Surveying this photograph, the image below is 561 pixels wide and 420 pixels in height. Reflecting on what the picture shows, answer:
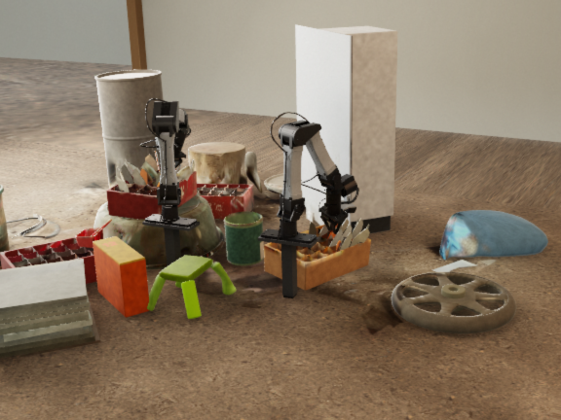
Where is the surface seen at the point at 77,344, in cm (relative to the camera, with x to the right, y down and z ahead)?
(-66.7, 44.3, 255.4)

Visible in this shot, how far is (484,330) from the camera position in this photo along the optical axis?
2549mm

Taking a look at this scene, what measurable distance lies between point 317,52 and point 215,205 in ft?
2.863

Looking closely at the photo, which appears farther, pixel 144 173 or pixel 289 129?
pixel 144 173

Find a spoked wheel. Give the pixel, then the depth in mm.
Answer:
(451, 294), 2693 mm

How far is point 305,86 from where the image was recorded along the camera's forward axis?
3474 millimetres

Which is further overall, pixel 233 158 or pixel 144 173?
pixel 233 158

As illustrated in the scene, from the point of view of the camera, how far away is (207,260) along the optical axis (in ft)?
9.401

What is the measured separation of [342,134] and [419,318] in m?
0.924

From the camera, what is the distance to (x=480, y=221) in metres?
3.167

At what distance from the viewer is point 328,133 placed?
3.311 meters

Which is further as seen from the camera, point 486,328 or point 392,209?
point 392,209

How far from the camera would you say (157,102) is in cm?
294.2

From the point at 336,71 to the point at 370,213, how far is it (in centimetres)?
67.2

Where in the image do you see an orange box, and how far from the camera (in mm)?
(125, 297), 2722 mm

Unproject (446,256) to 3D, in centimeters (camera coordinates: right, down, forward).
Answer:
(68.1, 19.0, 316.6)

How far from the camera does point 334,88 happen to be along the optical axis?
319.5cm

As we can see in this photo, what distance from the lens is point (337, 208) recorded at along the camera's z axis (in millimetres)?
2911

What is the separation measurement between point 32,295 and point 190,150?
61.78 inches
